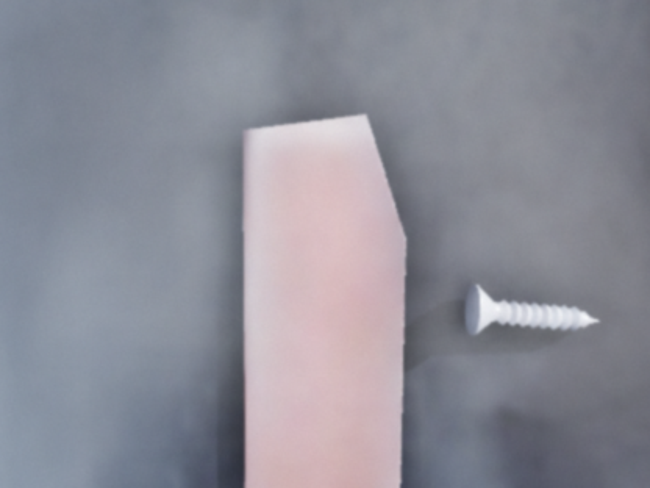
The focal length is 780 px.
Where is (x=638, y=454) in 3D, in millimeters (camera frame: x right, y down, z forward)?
(48, 32, 125)

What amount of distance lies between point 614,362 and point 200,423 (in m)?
0.07

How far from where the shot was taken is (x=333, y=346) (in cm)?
12.2

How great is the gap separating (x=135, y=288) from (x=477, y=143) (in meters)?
0.06

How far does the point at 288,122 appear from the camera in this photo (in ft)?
0.41

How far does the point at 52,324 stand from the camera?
0.408 feet

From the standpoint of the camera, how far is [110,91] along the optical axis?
12.4 centimetres

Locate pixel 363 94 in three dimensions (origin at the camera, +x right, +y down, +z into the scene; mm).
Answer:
(6, -24, 125)

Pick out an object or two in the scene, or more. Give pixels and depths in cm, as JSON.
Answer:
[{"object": "reddish wooden scrap", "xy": [305, 322], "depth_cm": 12.2}, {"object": "screw", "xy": [478, 319], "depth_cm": 11.7}]

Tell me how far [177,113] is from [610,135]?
0.229 ft

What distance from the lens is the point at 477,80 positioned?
125 mm

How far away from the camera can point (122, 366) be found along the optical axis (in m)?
0.12

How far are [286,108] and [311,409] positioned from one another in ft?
0.16

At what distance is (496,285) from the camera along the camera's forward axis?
0.12 meters

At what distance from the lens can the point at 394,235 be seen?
0.400ft
